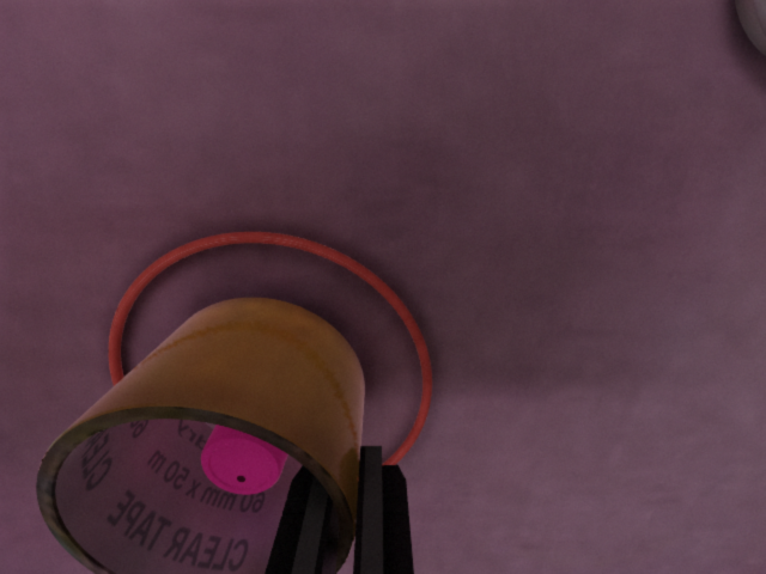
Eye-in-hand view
### what's the forward distance to the orange ring seen at (134, 286) from the fingertips along the tool axis
around 2.1 inches

### How far should the fingers shift up or down, in the wrist frame, to be in line with the orange ring seen at (134, 286)?
up 1.7 inches

### Determine if the orange ring seen at (134, 286) is positioned left of the end effector. Write 1 for yes and 0 for no.
1

